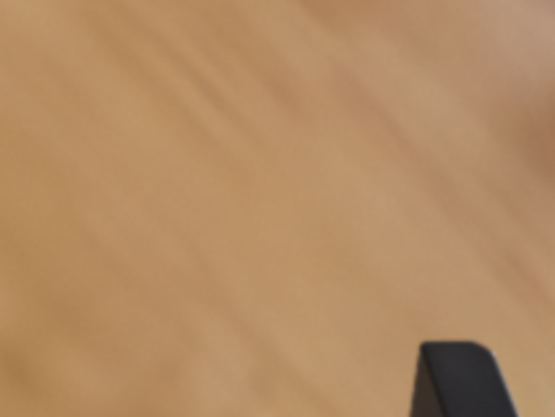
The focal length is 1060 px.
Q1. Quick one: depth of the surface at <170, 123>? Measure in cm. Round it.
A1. 24 centimeters

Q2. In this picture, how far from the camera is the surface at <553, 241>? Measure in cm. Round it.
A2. 29 centimeters

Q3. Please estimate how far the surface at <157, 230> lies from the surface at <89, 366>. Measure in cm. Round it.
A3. 3 centimeters

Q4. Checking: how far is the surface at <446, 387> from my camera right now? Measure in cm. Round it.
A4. 12 centimeters

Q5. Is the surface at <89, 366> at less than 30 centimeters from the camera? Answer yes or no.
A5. yes

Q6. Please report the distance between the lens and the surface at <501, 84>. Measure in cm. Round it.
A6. 29 centimeters

